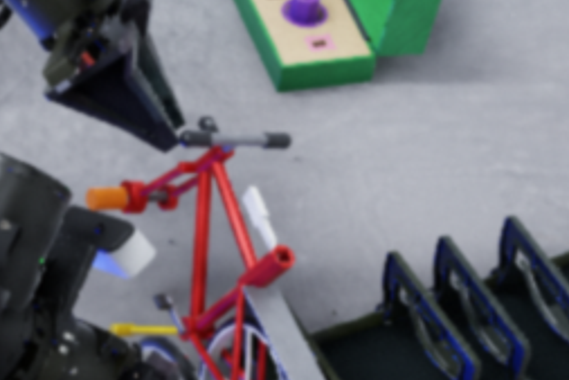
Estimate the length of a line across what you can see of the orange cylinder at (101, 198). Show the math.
Actual size ~ 2.7 cm
Opposite edges: (86, 198), (130, 198)
Size in the image = 130 - 86 = 44 px
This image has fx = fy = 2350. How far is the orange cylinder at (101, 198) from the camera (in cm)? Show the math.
Depth = focal length * actual size / size in the image = 2350 * 2.7 / 44 = 144.2 cm
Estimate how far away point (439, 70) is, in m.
1.707
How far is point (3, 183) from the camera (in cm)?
120.0
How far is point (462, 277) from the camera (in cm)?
146.8
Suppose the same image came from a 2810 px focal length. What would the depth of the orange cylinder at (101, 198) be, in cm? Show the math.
Depth = focal length * actual size / size in the image = 2810 * 2.7 / 44 = 172.4 cm
